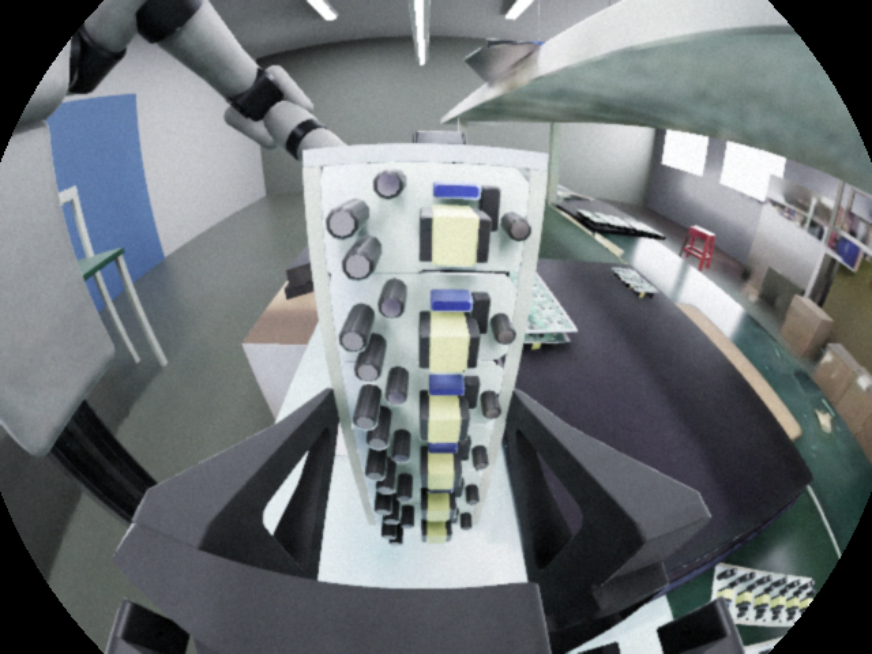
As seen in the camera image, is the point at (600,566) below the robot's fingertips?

yes

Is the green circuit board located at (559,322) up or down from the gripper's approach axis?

down

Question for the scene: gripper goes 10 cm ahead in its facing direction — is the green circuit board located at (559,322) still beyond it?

yes

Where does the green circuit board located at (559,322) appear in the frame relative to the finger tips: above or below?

above

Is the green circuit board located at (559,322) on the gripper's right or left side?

right

